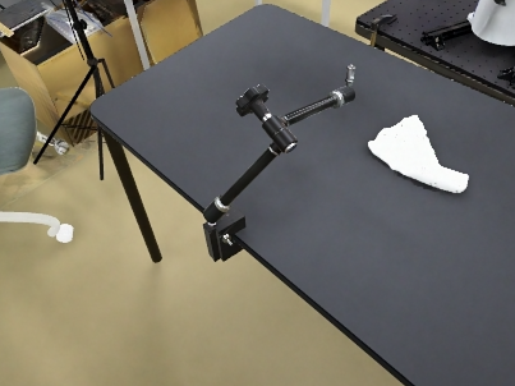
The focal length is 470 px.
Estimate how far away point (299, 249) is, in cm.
88.1
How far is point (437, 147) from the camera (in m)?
1.02
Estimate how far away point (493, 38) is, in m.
1.18
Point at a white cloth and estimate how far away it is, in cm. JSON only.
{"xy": [421, 165], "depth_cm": 94.5}
